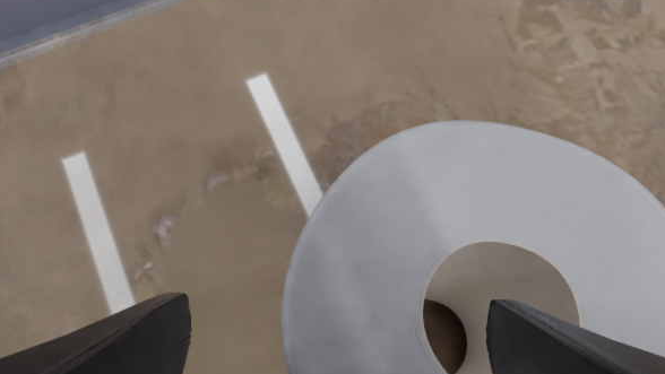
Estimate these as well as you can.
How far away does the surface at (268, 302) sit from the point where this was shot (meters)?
0.251m or so.

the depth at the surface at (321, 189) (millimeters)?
Around 269mm.

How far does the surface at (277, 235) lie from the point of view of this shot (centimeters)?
About 26.1cm from the camera.

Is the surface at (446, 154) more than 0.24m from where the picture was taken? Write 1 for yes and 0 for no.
0

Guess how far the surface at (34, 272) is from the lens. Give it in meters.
0.256m or so.

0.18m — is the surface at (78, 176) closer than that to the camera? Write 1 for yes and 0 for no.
0

